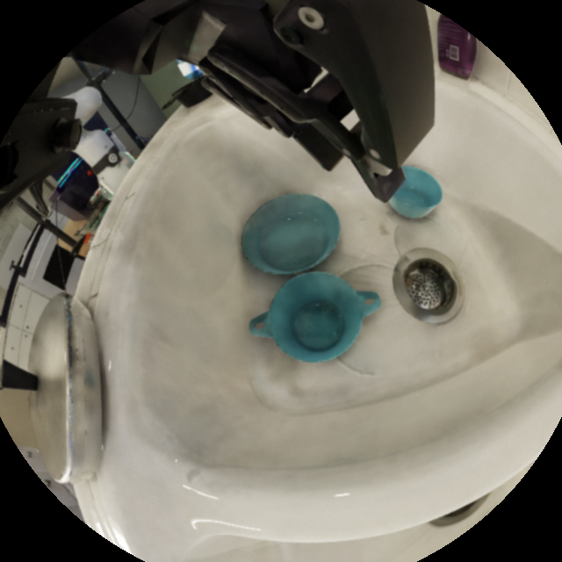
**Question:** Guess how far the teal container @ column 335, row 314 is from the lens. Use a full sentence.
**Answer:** The range from the camera to the teal container @ column 335, row 314 is 26.5 cm.

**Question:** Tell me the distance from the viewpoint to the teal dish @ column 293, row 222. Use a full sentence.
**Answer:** In camera coordinates, the teal dish @ column 293, row 222 has a depth of 34.6 cm.

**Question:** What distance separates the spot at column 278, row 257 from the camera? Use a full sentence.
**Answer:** The spot at column 278, row 257 appears at a camera distance of 32.3 cm.

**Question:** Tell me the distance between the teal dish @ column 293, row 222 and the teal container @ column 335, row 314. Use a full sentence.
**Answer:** As the crow flies, the teal dish @ column 293, row 222 to the teal container @ column 335, row 314 is 16.8 cm.

